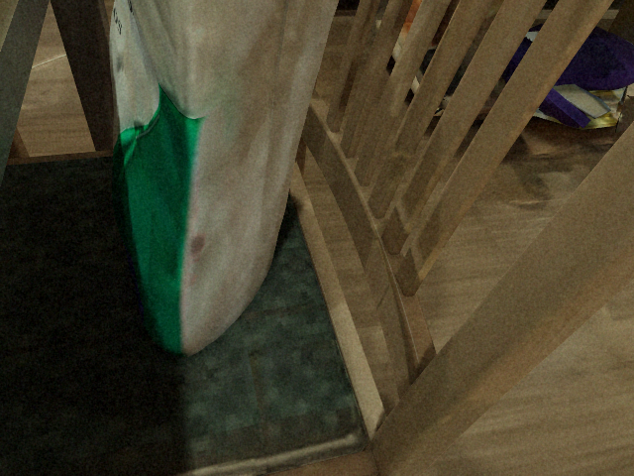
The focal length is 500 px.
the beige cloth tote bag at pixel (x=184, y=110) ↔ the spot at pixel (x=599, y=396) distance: 1011 millimetres
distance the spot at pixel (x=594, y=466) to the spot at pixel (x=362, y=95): 792 millimetres
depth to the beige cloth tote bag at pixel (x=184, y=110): 230 millimetres
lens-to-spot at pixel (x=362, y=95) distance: 481 millimetres
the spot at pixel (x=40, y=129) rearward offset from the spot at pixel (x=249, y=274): 876 millimetres
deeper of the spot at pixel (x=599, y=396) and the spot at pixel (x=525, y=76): the spot at pixel (x=599, y=396)
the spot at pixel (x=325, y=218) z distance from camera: 1196 millimetres
